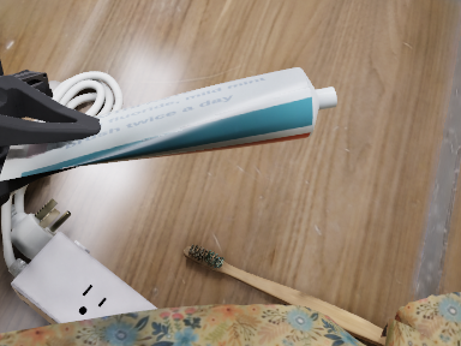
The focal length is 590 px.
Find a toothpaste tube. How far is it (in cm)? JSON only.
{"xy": [277, 118], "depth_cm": 29.3}
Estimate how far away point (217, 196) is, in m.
0.494
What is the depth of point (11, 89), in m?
0.320
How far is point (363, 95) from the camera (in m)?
0.561
